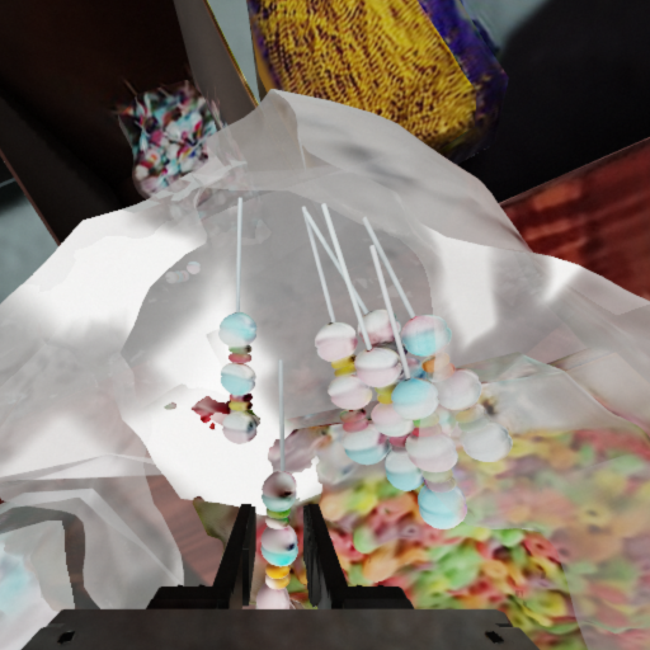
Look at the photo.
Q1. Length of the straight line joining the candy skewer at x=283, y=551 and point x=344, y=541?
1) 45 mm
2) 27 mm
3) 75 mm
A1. 1

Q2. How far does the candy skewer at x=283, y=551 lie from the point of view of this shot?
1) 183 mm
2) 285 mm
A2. 1

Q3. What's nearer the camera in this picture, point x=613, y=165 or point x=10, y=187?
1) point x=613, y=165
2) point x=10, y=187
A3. 1

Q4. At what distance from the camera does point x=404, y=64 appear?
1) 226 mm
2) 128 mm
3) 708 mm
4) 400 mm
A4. 3

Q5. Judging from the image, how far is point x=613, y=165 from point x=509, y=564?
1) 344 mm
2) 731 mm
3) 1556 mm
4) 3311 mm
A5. 1

